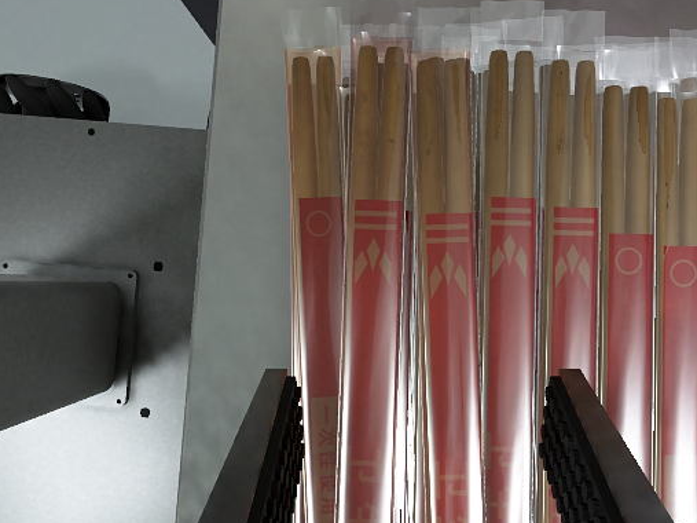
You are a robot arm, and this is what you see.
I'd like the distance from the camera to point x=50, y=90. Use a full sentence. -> The z-distance from the camera to point x=50, y=90 is 100.9 cm.
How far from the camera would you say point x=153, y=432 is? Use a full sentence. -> From where the picture was taken, point x=153, y=432 is about 84.0 cm away.
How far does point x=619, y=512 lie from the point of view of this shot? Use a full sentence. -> Seen from the camera, point x=619, y=512 lies at a depth of 9.5 cm.
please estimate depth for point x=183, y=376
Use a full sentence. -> In this image, the depth of point x=183, y=376 is roughly 84.0 cm.
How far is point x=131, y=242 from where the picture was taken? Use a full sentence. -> Seen from the camera, point x=131, y=242 lies at a depth of 85.0 cm.
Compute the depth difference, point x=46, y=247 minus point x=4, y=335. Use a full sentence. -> The range offset of point x=46, y=247 beyond point x=4, y=335 is 26.4 cm.
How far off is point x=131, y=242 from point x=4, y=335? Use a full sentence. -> The vector from point x=4, y=335 to point x=131, y=242 has a length of 27.3 cm.
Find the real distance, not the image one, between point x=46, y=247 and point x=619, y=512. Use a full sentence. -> Between point x=46, y=247 and point x=619, y=512, the distance is 87.7 cm.
